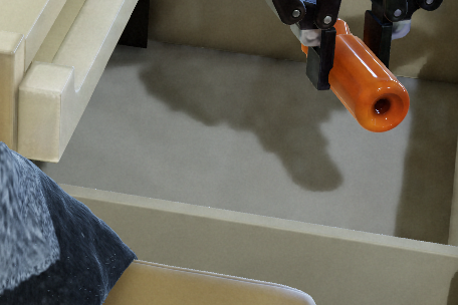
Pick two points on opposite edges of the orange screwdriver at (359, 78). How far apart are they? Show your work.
Actual size ≈ 3.1 cm
Opposite edges: (338, 98), (380, 60)
Size in pixels = √((380 − 338)² + (98 − 60)²) = 57 px
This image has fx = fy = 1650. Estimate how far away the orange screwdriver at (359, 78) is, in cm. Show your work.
Depth = focal length × actual size ÷ size in pixels = 1650 × 3.1 ÷ 57 = 89.7 cm
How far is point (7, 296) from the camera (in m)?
0.573
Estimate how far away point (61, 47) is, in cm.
79.5
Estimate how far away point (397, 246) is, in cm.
75.4
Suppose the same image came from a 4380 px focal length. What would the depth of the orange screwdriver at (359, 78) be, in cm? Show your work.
Depth = focal length × actual size ÷ size in pixels = 4380 × 3.1 ÷ 57 = 238.2 cm
